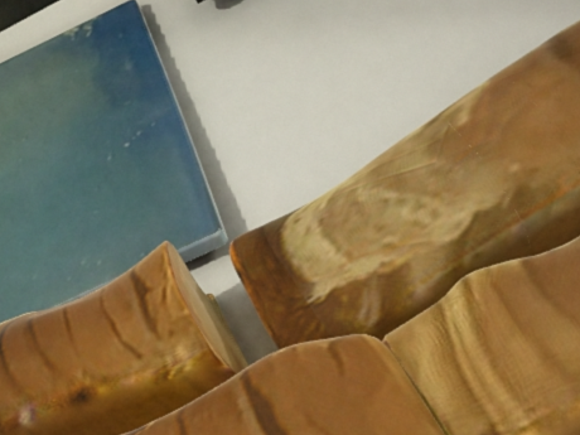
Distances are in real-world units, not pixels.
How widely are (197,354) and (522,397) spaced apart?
16.6 centimetres

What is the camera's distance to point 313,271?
1.806 ft

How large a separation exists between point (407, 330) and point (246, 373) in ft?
0.243

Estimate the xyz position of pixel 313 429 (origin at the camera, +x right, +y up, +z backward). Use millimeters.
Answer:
(10, -88, -453)

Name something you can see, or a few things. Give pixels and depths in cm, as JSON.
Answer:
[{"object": "golden loaf", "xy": [260, 265], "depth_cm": 57.2}]

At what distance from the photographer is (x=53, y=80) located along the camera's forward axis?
85.2cm

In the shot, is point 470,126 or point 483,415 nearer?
point 483,415

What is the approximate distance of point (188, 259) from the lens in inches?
26.27

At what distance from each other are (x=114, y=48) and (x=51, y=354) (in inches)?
14.53

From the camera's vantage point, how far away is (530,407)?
43.5 centimetres

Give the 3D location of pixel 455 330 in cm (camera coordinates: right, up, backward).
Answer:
(7.1, -4.8, -47.0)

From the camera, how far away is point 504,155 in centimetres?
52.2

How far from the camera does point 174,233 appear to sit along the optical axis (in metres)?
0.674

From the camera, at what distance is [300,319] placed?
0.536 meters

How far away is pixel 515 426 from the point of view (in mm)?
437

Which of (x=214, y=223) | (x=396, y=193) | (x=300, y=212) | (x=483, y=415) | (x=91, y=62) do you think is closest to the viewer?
(x=483, y=415)

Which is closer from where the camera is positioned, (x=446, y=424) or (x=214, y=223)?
(x=446, y=424)
